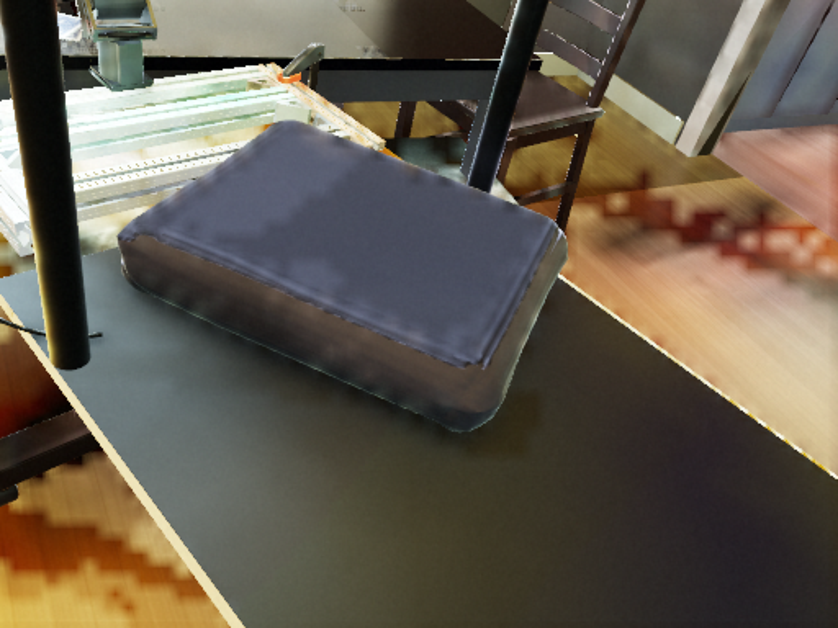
In this image, is the dark blue-grey case near x=283, y=223 narrower than 0.7 m?
(a) Yes
(b) No
a
Could you tell me how far apart the dark blue-grey case near x=283, y=223 and the chair near x=531, y=125 really are?
(a) 1.35 m
(b) 4.64 m
(c) 2.50 m
(d) 0.73 m
a
